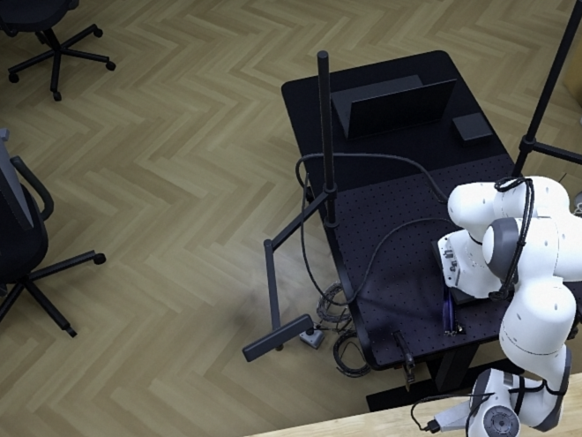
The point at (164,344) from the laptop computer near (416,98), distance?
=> 1.45 m
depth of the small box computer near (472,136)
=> 1.85 m
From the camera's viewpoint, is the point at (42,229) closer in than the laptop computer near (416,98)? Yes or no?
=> No
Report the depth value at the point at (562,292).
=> 0.90 m
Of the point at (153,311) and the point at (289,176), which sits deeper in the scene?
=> The point at (289,176)
